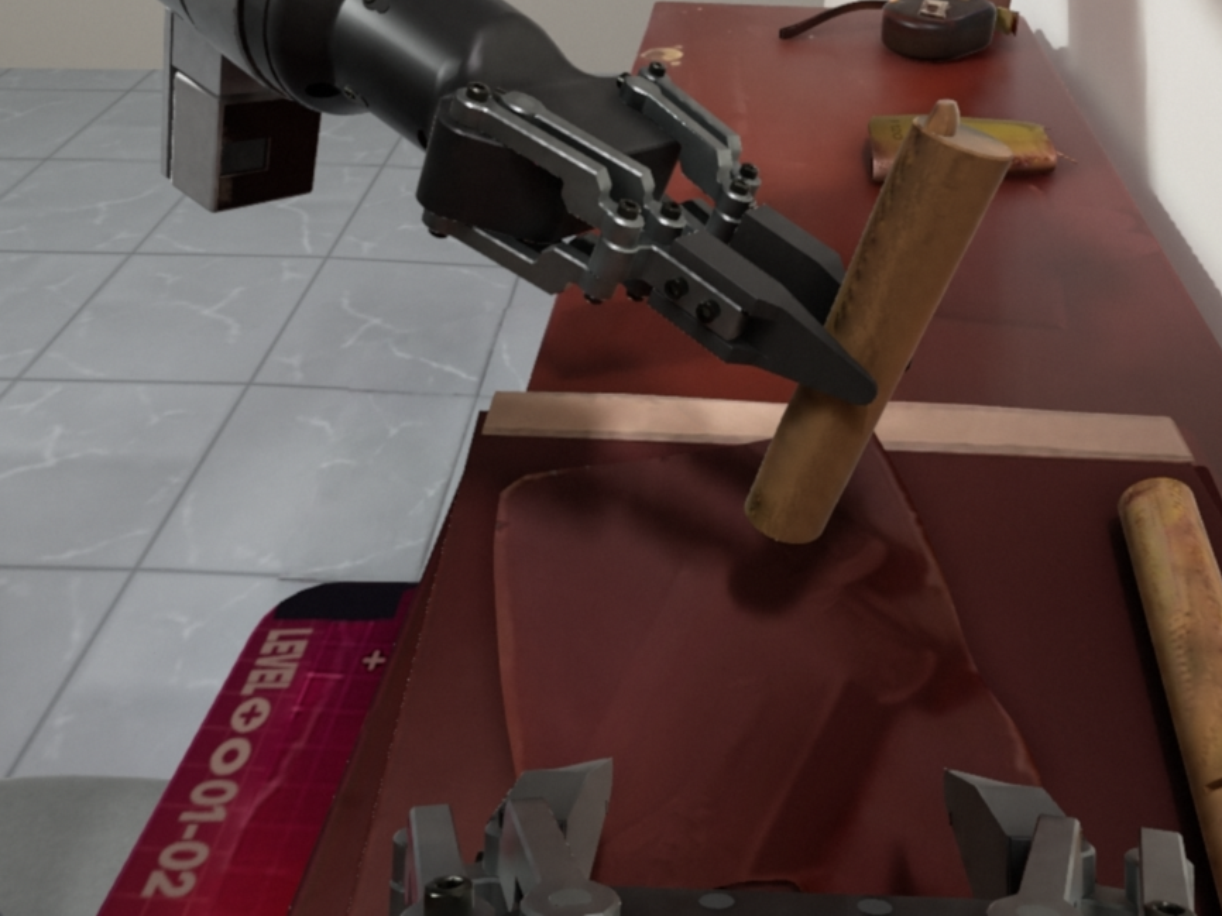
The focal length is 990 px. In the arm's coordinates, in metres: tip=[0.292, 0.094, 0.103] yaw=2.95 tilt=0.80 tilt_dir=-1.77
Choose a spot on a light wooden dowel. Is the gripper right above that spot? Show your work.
Light wooden dowel: pixel (1166, 551)
Going straight down, the gripper lands at: (767, 860)
Error right in the image ~ 0.119 m
Error up in the image ~ 0.087 m
Image right, in the arm's axes = (cos(yaw), sin(yaw)) = (cos(2.95), sin(2.95)) = (-0.982, 0.190)
Image up, in the arm's axes = (-sin(yaw), cos(yaw)) = (-0.190, -0.982)
Move = error right * image right + error up * image up = 0.119 * (-0.982, 0.190) + 0.087 * (-0.190, -0.982) = (-0.133, -0.063) m
Goal = tip + move = (0.292, 0.094) + (-0.133, -0.063) = (0.159, 0.031) m
Distance to move = sqrt((-0.133)**2 + (-0.063)**2) = 0.147 m
Lined up (within 0.02 m)? 0.147 >= 0.02, so no
